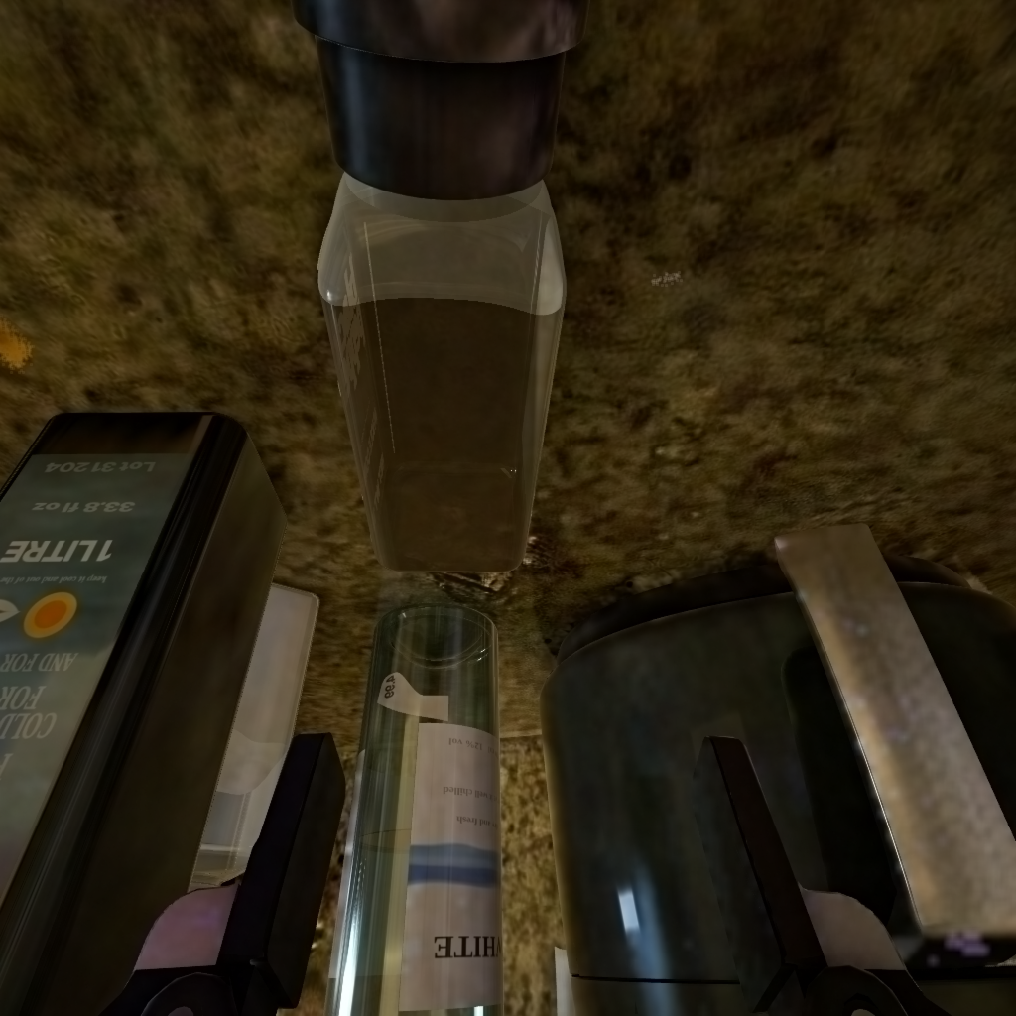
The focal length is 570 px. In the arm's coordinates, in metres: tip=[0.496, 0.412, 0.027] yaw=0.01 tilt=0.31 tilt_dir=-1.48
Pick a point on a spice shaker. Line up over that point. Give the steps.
Spice shaker: pixel (481, 378)
Going straight down, the gripper lands at: (509, 485)
Gap right in the image ≈ -0.008 m
Gap up in the image ≈ 0.039 m
Image right, in the arm's axes = (cos(yaw), sin(yaw)) = (cos(0.01), sin(0.01)) = (1.000, 0.010)
Image up, in the arm's axes = (-sin(yaw), cos(yaw)) = (-0.010, 1.000)
Move = gap right · image right + gap up · image up = -0.008 · (1.000, 0.010) + 0.039 · (-0.010, 1.000) = (-0.008, 0.039) m
Target = tip + move = (0.496, 0.412) + (-0.008, 0.039) = (0.488, 0.451) m
Distance to move = √((-0.008)² + 0.039²) = 0.040 m
Lined up already (within 0.02 m)? 0.040 ≥ 0.02, so no
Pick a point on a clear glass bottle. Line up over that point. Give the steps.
Clear glass bottle: pixel (406, 808)
Going straight down, the gripper lands at: (509, 485)
Gap right in the image ≈ -0.048 m
Gap up in the image ≈ -0.162 m
Image right, in the arm's axes = (cos(yaw), sin(yaw)) = (cos(0.01), sin(0.01)) = (1.000, 0.010)
Image up, in the arm's axes = (-sin(yaw), cos(yaw)) = (-0.010, 1.000)
Move = gap right · image right + gap up · image up = -0.048 · (1.000, 0.010) + (-0.162) · (-0.010, 1.000) = (-0.046, -0.162) m
Target = tip + move = (0.496, 0.412) + (-0.046, -0.162) = (0.450, 0.250) m
Distance to move = √((-0.046)² + (-0.162)²) = 0.168 m
Lined up already (within 0.02 m)? 0.168 ≥ 0.02, so no
